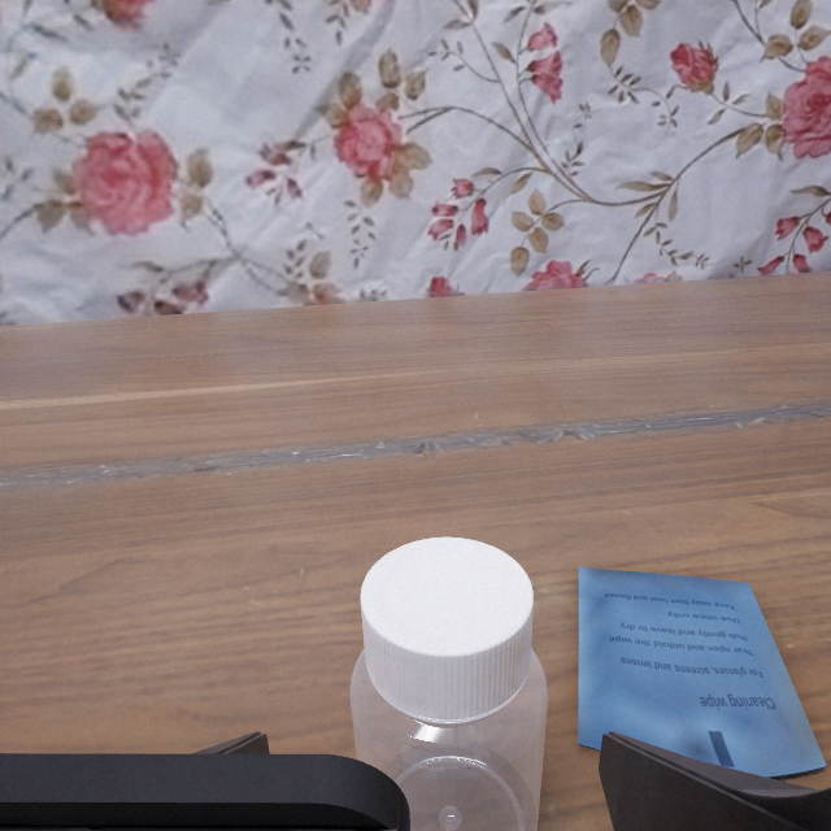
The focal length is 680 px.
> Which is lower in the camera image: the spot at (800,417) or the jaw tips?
the jaw tips
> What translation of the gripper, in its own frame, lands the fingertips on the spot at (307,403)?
left by 7.6 centimeters, down by 3.5 centimeters, forward by 27.8 centimeters
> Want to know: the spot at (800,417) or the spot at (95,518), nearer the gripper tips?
the spot at (95,518)
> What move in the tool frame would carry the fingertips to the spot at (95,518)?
left by 15.6 centimeters, down by 4.3 centimeters, forward by 15.9 centimeters
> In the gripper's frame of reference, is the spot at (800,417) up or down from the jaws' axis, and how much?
down by 2.7 centimeters
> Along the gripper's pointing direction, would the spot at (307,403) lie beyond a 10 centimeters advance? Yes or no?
yes
